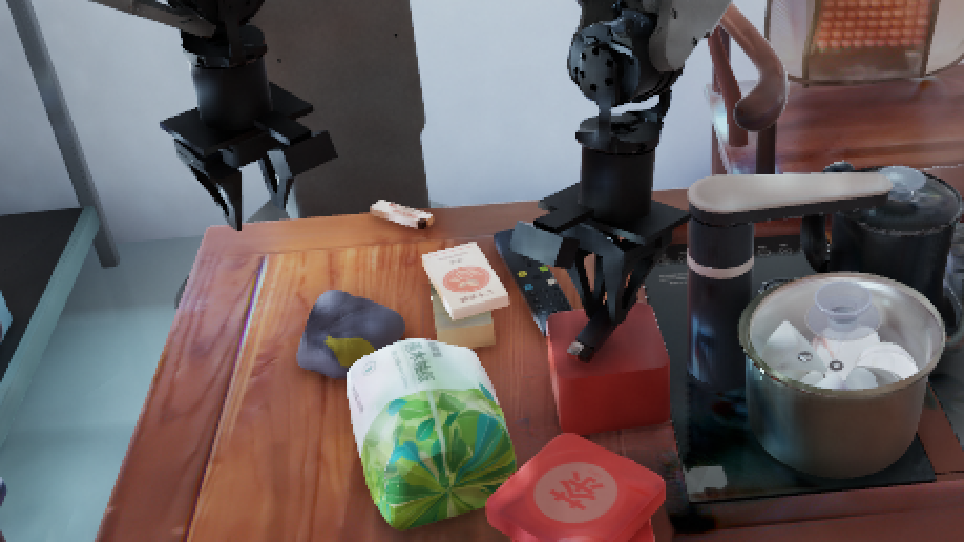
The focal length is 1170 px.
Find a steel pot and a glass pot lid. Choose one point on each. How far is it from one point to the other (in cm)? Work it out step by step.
Steel pot: at (839, 452), depth ~ 92.1 cm
Glass pot lid: at (902, 341), depth ~ 91.2 cm
Difference in the image plane ~ 10.1 cm
Depth difference = 92.1 - 91.2 = 0.9 cm
Straight-line distance = sqrt(difference in the image plane**2 + depth difference**2) = sqrt(10.1**2 + 0.9**2) = 10.1 cm
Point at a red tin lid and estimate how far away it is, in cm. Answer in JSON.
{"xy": [605, 494], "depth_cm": 79.4}
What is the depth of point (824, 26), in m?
2.026
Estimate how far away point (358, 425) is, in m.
0.939
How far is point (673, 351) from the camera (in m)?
1.096
